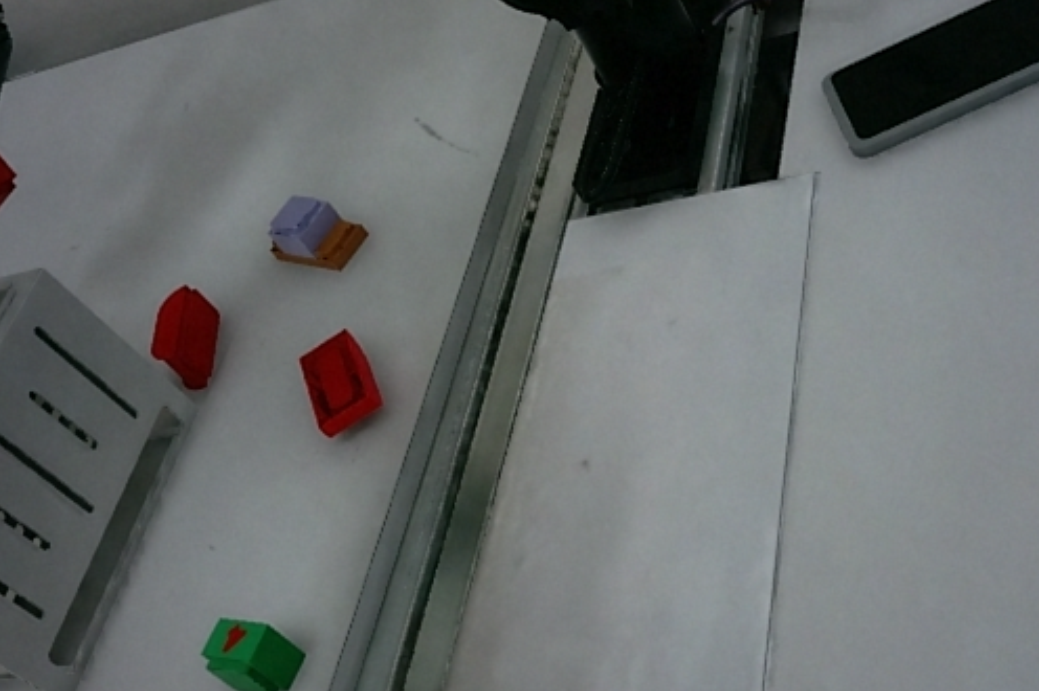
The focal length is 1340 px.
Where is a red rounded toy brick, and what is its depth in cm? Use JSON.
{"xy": [179, 350], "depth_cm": 79.8}
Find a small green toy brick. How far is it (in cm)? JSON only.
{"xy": [267, 669], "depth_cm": 61.7}
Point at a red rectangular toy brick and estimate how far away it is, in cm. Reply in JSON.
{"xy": [346, 403], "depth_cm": 71.4}
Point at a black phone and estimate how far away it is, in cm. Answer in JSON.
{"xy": [943, 53], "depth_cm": 71.0}
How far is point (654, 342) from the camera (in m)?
0.67
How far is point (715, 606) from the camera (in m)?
0.56
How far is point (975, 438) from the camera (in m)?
0.56
